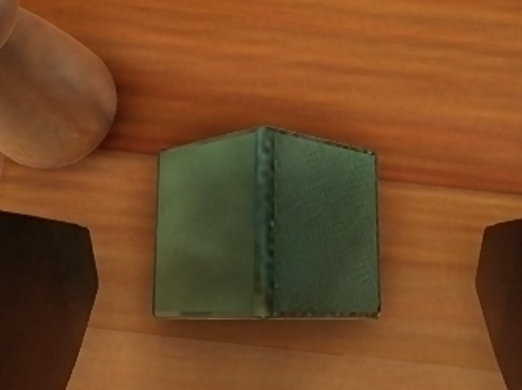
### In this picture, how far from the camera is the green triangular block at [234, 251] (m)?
around 0.121 m

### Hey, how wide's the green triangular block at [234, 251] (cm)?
around 4.0 cm

